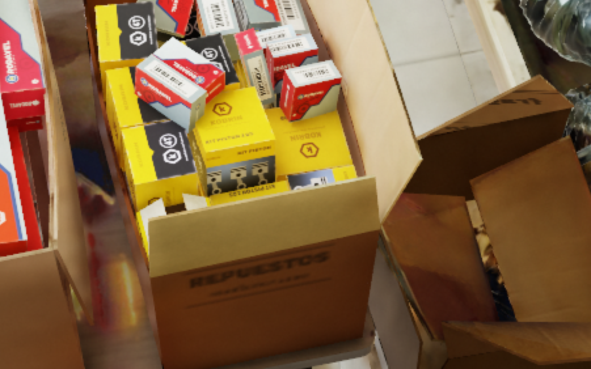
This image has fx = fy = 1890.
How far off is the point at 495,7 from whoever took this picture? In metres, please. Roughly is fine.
2.8 m

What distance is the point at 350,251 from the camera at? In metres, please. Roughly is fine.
1.9 m

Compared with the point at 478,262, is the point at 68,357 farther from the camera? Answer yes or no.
No

